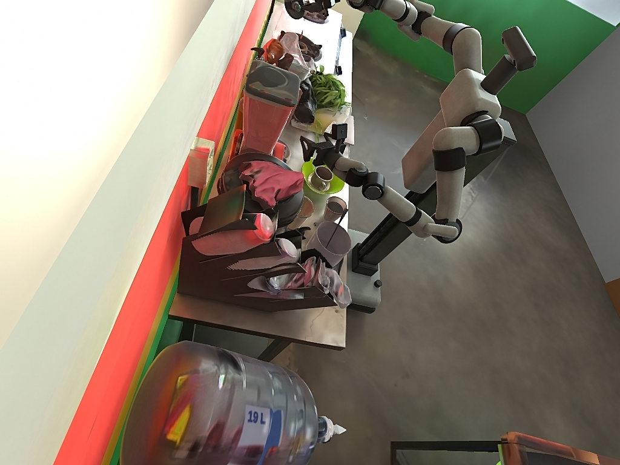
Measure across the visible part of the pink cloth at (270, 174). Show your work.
True span ≈ 10.9 cm
Endpoints: (262, 161), (285, 199)
Span in the image = √((285 − 262)² + (199 − 161)²) = 44 px
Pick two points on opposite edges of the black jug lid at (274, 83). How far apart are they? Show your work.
True span ≈ 13.1 cm
Endpoints: (248, 74), (299, 92)
Span in the image = √((299 − 248)² + (92 − 74)²) = 54 px
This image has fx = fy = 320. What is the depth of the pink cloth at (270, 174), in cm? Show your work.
Distance from the camera = focal length × true span ÷ span in the image = 320 × 10.9 ÷ 44 = 79.3 cm
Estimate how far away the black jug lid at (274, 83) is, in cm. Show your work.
Distance from the camera = focal length × true span ÷ span in the image = 320 × 13.1 ÷ 54 = 77.6 cm
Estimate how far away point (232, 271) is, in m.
0.762
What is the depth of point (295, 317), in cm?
96.3
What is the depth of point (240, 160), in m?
0.839
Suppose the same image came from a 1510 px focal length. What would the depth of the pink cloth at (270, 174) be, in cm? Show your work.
Distance from the camera = focal length × true span ÷ span in the image = 1510 × 10.9 ÷ 44 = 374.1 cm
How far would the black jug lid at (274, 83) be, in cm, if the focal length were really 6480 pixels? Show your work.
Distance from the camera = focal length × true span ÷ span in the image = 6480 × 13.1 ÷ 54 = 1572.0 cm
